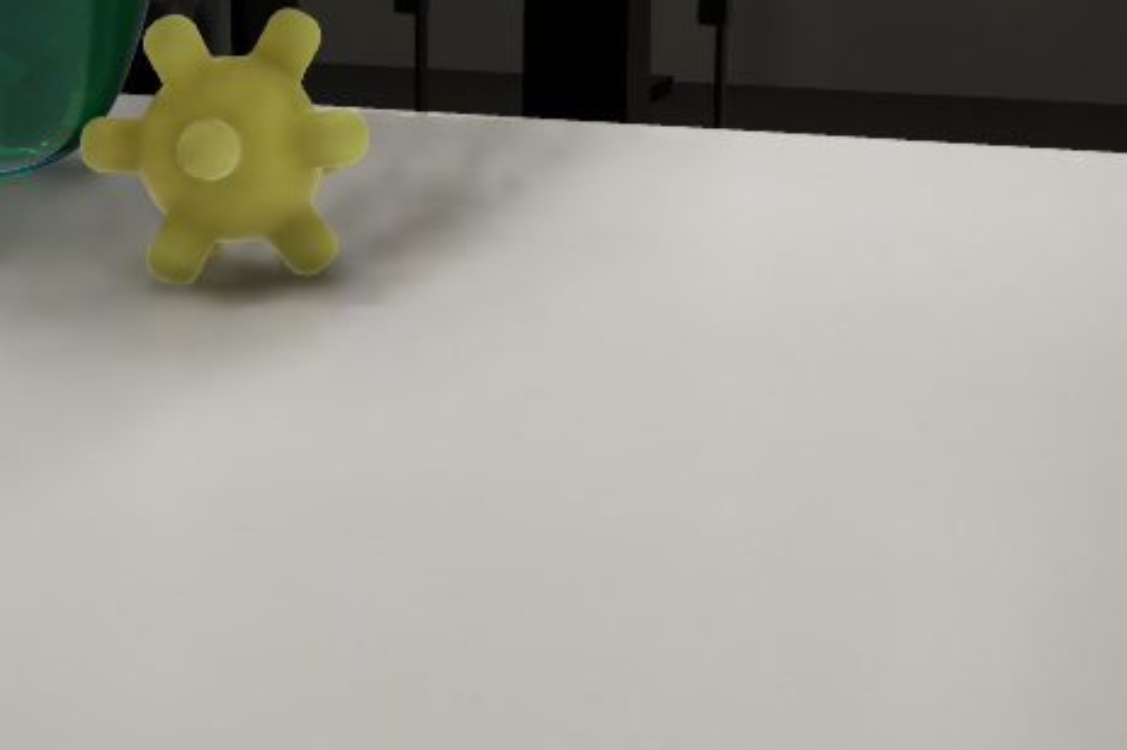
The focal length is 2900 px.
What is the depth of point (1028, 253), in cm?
79.9
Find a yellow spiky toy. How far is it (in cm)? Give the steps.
Location: (197, 146)
Edges: (80, 155), (368, 137)
Size in the image = √((368 - 80)² + (155 - 137)²) = 289 px
True size ≈ 7.8 cm
Distance = focal length × true size / size in the image = 2900 × 7.8 / 289 = 78.3 cm
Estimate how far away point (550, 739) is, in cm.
42.7
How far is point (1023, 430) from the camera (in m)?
0.61
